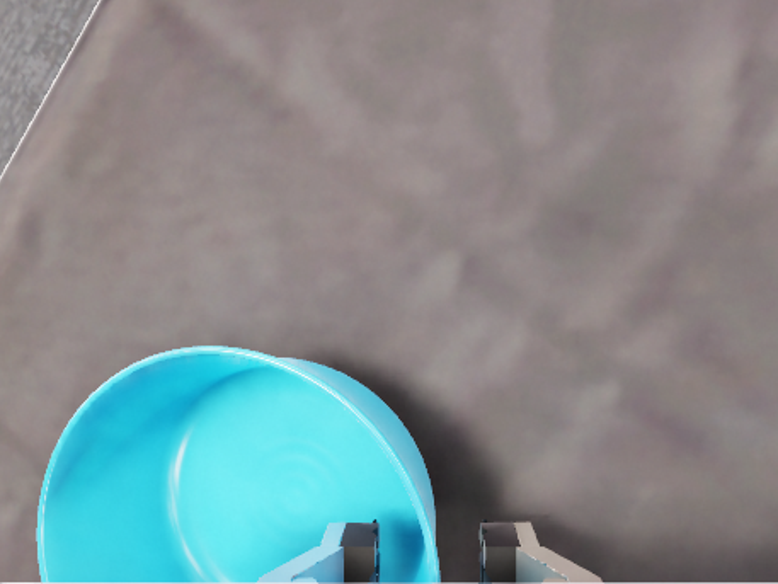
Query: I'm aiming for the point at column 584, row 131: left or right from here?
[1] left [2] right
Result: 2
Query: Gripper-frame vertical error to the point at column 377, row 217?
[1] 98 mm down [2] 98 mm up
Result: 2
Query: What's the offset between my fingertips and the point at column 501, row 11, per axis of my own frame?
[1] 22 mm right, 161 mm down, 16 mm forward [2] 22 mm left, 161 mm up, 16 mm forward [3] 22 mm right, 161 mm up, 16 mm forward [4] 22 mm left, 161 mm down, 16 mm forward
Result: 3
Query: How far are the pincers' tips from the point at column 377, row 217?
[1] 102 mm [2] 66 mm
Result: 1
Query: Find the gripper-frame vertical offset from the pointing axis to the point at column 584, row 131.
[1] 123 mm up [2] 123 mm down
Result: 1
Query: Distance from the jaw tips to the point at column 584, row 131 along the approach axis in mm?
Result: 10 mm
